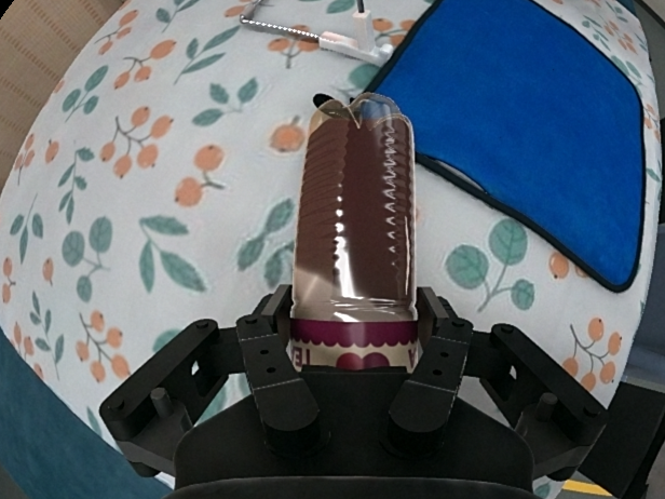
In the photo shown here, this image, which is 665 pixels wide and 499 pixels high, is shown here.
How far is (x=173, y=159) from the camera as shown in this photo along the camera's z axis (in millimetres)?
213

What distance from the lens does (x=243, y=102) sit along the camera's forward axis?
218mm

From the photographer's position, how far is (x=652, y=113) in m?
0.21

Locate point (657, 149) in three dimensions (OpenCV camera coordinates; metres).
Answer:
(0.383, -0.134, 0.200)

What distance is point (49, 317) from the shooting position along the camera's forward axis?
198 mm

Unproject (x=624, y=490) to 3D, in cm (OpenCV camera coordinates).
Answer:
(33.1, 27.7, 14.8)

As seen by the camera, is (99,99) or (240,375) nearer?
(240,375)

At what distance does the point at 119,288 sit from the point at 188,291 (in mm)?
67

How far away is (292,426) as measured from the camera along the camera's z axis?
51 mm

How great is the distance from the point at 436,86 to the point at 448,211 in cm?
10.4

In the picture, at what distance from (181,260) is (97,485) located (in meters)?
0.26

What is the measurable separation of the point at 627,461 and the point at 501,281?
1.045ft

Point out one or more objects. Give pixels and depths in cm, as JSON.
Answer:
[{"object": "blue cloth", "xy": [510, 111], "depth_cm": 20.5}, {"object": "wire rack", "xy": [363, 42], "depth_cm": 19.9}, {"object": "drink bottle", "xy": [365, 295], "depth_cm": 12.0}]

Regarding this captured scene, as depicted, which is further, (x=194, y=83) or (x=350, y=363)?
(x=194, y=83)

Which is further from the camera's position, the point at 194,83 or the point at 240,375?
the point at 194,83

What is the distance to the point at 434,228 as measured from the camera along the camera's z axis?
0.650ft

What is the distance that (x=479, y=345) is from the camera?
0.318 feet

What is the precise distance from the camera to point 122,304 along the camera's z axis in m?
0.20
